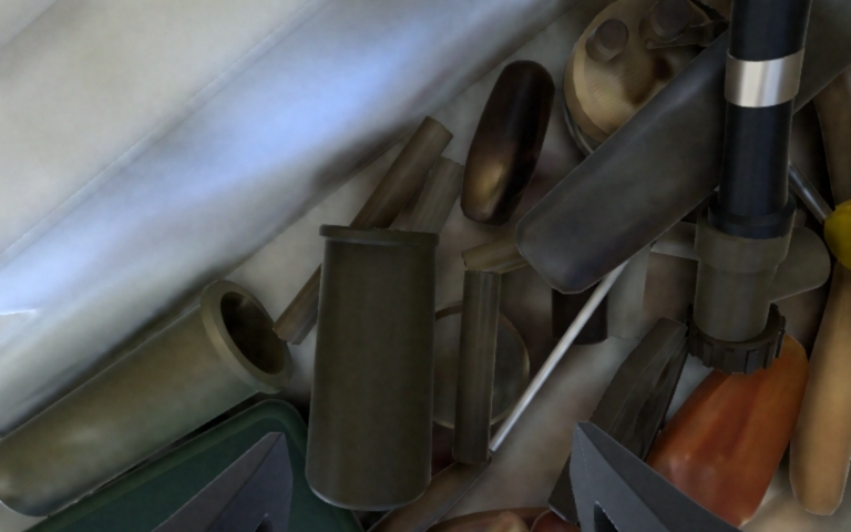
Work out how far left or right the glossy dark brown capsule near <520, 111> is from the claw. Report lengths in m. Positive means right.
0.038
What lateral offset separates the dark gray wrench near <591, 245> from the gripper's fingertips, in m? Count right as positive.
0.059
What forward advance puts the fingertips level with the olive sleeve near <141, 396>, in m?
0.084
Side offset from my fingertips to the olive sleeve near <141, 396>, in m? Use signs: + is right.
-0.109
From the wrist cam's point of view, where is point <356, 41> relative to the gripper's aim, horizontally and vertically, in m? Use signs: + is right and down.
(-0.016, -0.074)
